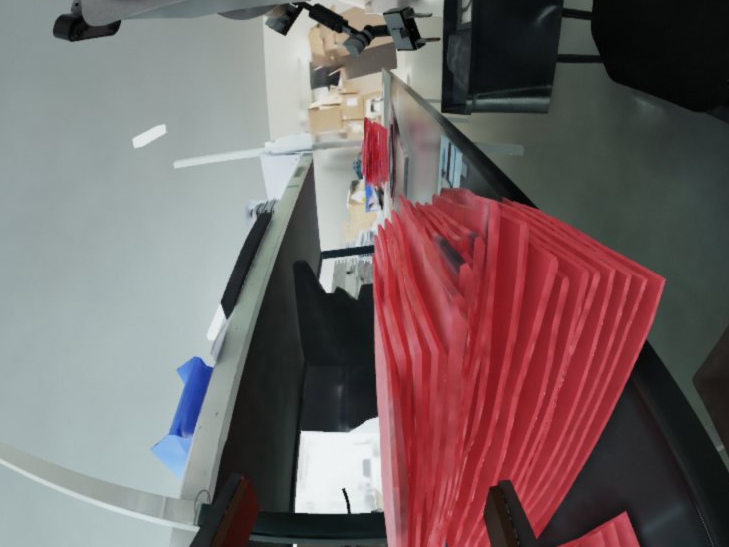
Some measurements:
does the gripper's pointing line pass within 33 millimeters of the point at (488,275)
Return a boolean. False
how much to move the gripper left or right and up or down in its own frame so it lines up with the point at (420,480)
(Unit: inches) To center the point at (420,480) on the tool axis, the gripper moves 0.7 inches to the right and 0.9 inches down.
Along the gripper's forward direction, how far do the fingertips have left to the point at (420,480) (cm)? 3.2 centimeters or so.
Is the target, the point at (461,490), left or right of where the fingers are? Right, judging by the image.
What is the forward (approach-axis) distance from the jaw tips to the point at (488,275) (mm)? 69 millimeters along the approach axis.
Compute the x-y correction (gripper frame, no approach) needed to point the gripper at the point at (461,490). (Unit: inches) The sideways and vertical offset from the gripper's axis to the point at (461,490) is 2.4 inches to the right and 5.1 inches down.
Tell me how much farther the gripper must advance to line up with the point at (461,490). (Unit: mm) Around 118 millimeters to go.
